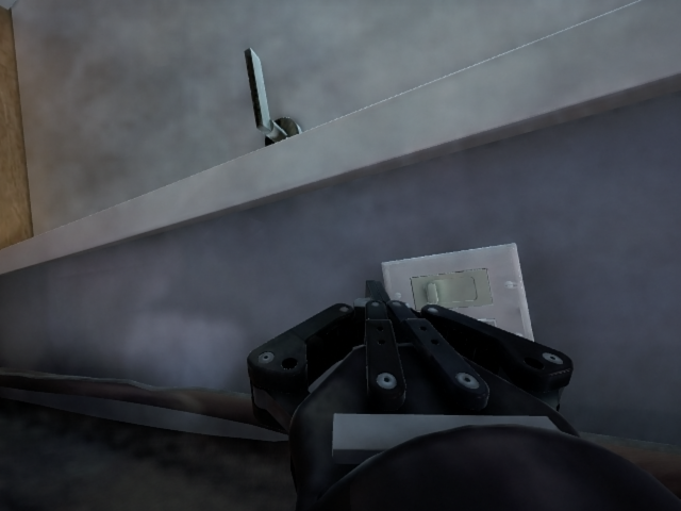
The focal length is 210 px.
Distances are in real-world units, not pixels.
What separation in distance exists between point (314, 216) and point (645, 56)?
275 millimetres

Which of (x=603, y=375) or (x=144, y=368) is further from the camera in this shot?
(x=144, y=368)

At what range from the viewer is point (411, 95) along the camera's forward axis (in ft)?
0.64

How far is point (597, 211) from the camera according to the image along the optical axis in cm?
17.5

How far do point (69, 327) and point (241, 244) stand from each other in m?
0.46

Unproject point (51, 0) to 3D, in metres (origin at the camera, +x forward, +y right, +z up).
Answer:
(0.610, -0.823, 0.726)

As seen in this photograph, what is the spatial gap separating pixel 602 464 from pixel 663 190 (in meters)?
0.26

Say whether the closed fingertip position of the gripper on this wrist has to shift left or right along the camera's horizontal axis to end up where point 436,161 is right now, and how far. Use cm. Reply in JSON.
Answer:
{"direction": "right", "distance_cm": 7.0}

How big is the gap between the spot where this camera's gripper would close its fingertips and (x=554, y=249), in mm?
164

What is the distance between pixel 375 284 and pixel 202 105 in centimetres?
51.9

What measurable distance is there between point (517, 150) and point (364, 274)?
0.591 feet

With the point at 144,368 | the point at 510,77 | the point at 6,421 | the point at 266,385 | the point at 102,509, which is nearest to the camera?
the point at 266,385

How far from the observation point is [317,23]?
34.5 cm

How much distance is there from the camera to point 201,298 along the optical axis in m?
0.32

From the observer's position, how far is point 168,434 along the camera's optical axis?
0.34 m

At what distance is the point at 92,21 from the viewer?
0.55 meters

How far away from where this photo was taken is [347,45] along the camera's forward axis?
1.081 ft

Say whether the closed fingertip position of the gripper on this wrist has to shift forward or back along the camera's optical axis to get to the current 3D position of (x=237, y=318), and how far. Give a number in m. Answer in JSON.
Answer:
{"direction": "forward", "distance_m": 0.125}

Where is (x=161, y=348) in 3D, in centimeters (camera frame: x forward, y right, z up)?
(34.5, -28.9, -15.0)

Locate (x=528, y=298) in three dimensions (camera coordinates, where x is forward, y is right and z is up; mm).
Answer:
(191, 168, -38)

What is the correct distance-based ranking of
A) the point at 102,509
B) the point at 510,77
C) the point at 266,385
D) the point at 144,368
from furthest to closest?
the point at 144,368 → the point at 102,509 → the point at 510,77 → the point at 266,385

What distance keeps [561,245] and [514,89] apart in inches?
5.23

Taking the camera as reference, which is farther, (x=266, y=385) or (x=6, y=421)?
(x=6, y=421)

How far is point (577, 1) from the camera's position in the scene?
0.24 metres

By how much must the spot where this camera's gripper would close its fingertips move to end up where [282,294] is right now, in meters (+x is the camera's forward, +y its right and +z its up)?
(0.101, -0.099, -0.020)

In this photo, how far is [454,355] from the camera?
0.08 m

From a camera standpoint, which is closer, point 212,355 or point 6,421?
point 212,355
